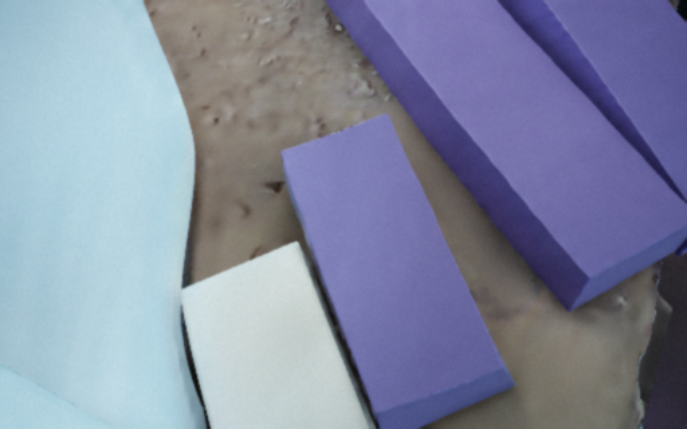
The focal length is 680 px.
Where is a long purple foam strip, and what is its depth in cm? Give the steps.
Location: (570, 152)
Opposite edges: (449, 168), (562, 72)
Apparent span = sqrt((562 - 449)**2 + (168 - 72)**2) = 148 px
True span ~ 12.6 cm
Distance = focal length * true span / apparent span = 680 * 12.6 / 148 = 57.9 cm
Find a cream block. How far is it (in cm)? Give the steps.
Location: (247, 370)
Opposite edges: (201, 389), (336, 334)
Apparent span = sqrt((336 - 201)**2 + (389 - 334)**2) = 146 px
True span ~ 10.3 cm
Distance = focal length * true span / apparent span = 680 * 10.3 / 146 = 48.0 cm
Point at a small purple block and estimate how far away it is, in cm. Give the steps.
Location: (393, 313)
Opposite edges: (328, 135), (450, 414)
Apparent span = sqrt((450 - 328)**2 + (414 - 135)**2) = 305 px
True span ~ 24.4 cm
Distance = focal length * true span / apparent span = 680 * 24.4 / 305 = 54.4 cm
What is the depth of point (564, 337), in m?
0.536
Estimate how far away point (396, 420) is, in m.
0.481
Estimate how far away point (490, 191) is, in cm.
57.1
